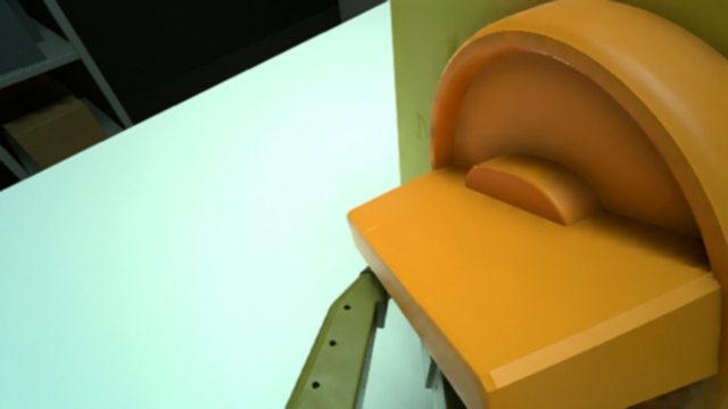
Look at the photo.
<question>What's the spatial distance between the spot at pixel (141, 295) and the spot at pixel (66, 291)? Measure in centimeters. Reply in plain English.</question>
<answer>The vector from the spot at pixel (141, 295) to the spot at pixel (66, 291) has a length of 7 cm.</answer>
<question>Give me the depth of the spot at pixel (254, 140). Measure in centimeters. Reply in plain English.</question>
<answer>The image puts the spot at pixel (254, 140) at a depth of 44 cm.</answer>
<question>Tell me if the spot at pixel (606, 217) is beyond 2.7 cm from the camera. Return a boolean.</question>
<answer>true</answer>
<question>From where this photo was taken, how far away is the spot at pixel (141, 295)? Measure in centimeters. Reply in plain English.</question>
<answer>The range from the camera to the spot at pixel (141, 295) is 30 cm.</answer>
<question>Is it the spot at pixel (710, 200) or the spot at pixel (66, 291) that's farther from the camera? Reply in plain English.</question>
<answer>Of the two, the spot at pixel (710, 200) and the spot at pixel (66, 291), the farther is the spot at pixel (66, 291).</answer>
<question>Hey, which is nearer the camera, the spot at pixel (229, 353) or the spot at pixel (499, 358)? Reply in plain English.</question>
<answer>Measured from the camera, the closer of the spot at pixel (229, 353) and the spot at pixel (499, 358) is the spot at pixel (499, 358).</answer>
